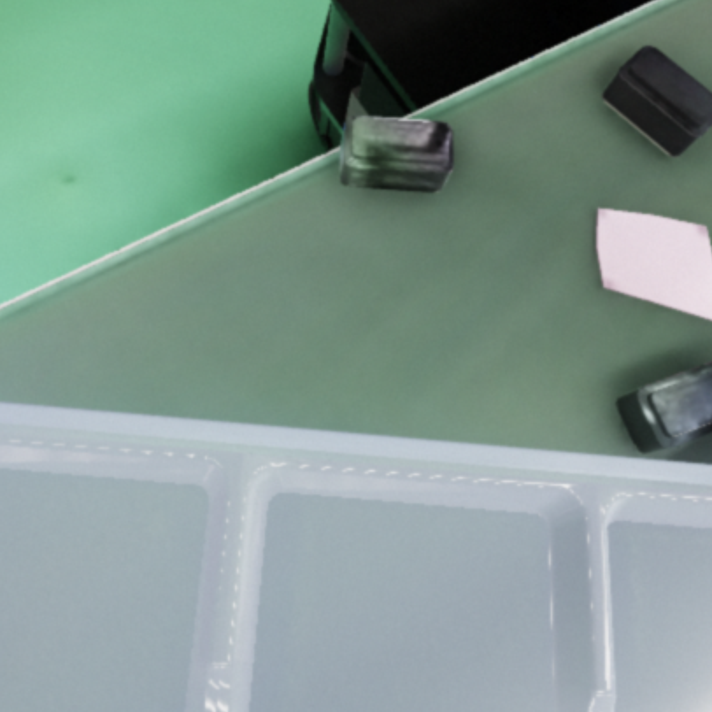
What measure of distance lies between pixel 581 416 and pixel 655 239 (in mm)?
51

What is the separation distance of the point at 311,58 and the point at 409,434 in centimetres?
96.8

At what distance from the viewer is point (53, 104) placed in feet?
3.140

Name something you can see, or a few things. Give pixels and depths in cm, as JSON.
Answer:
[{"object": "pale pink paper scrap", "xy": [679, 283], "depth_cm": 18.9}, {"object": "dark rectangular block", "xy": [702, 398], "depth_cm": 16.9}, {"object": "black block", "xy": [670, 111], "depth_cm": 19.0}]

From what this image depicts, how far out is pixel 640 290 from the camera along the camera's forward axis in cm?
18.7

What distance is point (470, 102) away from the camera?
0.197 metres

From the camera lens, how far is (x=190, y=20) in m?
1.018

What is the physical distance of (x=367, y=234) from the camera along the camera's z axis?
0.183m

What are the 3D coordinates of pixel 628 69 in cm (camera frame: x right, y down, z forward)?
(7.0, -7.5, 19.1)

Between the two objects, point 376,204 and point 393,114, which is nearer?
point 376,204

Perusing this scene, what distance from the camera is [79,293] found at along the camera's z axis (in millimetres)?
170

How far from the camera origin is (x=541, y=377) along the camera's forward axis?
0.590ft

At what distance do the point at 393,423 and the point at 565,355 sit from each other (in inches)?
1.82

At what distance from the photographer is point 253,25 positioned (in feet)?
3.377

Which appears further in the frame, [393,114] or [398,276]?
[393,114]

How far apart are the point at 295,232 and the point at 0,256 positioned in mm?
843

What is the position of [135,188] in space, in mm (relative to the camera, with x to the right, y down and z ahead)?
(-293, -223, 942)
